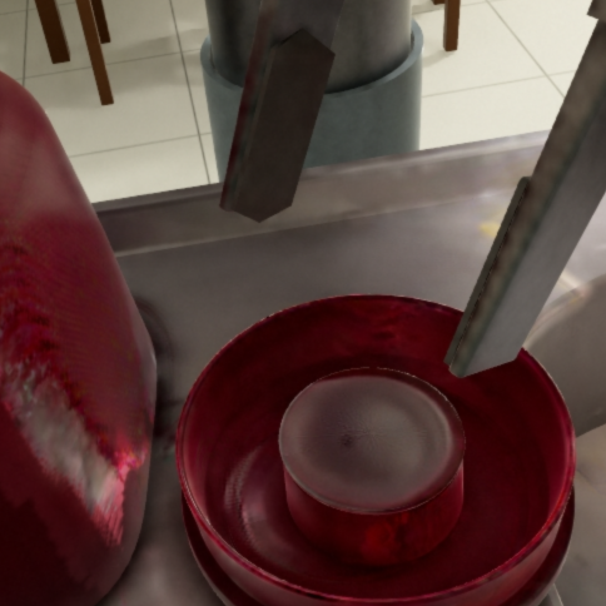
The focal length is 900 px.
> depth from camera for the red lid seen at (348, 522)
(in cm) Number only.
27.8
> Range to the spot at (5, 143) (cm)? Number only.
25.0
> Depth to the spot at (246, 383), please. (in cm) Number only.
33.3
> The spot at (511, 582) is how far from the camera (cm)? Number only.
25.9
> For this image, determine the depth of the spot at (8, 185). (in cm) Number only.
24.7
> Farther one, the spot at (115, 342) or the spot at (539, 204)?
spot at (115, 342)
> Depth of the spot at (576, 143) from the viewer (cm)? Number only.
19.2
